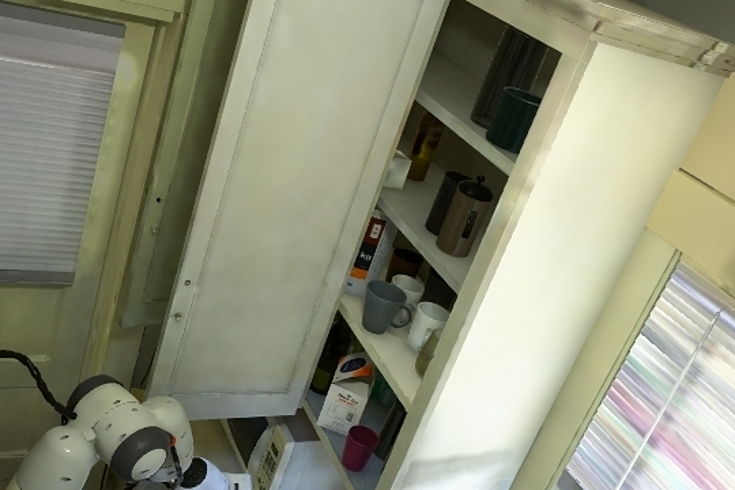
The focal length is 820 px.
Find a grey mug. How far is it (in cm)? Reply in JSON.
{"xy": [379, 311], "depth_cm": 182.8}
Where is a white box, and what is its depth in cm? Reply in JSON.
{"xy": [345, 389], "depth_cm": 195.3}
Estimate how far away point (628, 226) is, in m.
1.54
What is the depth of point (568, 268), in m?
1.54
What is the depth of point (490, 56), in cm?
201.7
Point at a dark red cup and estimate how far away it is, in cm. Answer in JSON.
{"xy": [358, 453], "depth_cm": 185.8}
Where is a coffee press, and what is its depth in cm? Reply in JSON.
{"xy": [453, 229], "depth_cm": 164.0}
